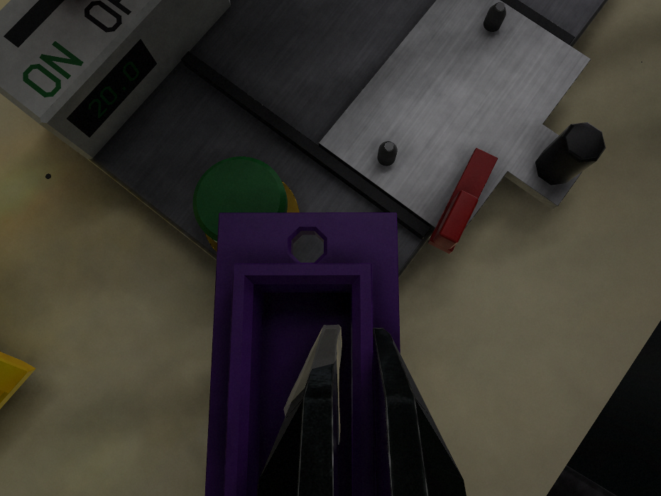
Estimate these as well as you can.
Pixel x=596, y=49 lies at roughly 25.6 centimetres from the camera.
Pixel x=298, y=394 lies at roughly 10.8 centimetres from the camera.
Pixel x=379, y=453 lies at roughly 11.0 centimetres from the camera.
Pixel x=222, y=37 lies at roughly 23.5 centimetres from the camera.
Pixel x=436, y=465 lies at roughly 9.1 centimetres from the camera.
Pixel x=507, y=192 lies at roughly 24.2 centimetres from the camera.
